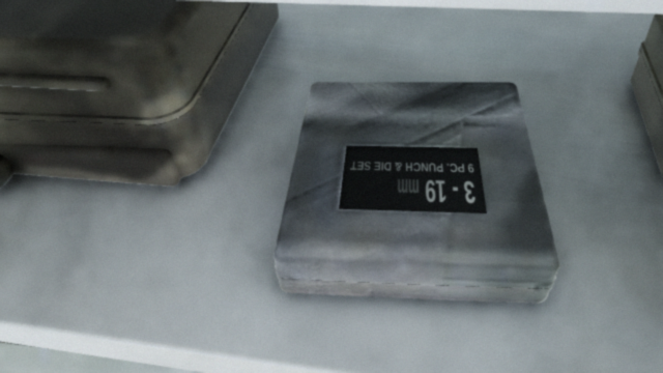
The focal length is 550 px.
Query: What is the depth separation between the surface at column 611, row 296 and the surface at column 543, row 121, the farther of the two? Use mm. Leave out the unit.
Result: 110
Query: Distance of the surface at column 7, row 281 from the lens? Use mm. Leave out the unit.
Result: 340
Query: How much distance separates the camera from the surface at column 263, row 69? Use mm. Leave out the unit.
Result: 489
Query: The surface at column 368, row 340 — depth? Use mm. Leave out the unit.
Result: 296
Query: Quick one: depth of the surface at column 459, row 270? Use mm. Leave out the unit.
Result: 287
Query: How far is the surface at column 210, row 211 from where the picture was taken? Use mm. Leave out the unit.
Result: 370
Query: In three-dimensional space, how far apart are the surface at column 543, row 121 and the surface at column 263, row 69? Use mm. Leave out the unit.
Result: 238
